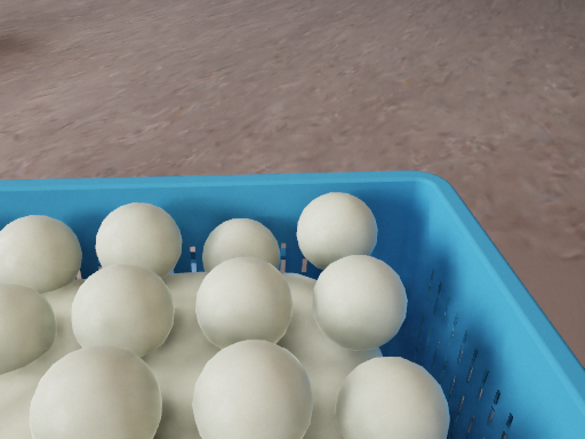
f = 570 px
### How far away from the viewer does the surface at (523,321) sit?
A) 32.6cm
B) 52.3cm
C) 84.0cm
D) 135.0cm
A

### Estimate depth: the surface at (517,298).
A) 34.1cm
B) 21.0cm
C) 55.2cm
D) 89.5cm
A

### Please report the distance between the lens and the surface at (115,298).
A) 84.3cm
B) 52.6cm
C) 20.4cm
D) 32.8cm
D

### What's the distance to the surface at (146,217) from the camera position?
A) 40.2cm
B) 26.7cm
A

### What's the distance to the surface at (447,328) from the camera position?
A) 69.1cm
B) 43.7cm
B

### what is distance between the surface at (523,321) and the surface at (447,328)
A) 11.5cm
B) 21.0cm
A

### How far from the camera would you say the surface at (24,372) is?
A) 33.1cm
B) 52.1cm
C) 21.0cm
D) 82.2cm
A

